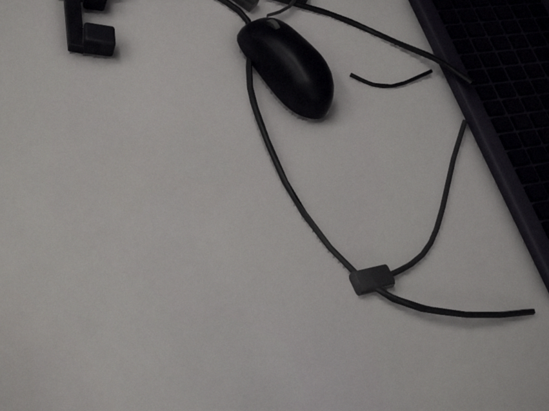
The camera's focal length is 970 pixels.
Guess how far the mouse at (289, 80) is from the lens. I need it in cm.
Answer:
86.3
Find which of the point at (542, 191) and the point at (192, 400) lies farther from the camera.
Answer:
point at (542, 191)
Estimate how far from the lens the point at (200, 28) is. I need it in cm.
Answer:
90.3
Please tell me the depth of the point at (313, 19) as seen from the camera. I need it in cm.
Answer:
96.1
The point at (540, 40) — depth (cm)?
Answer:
102.2
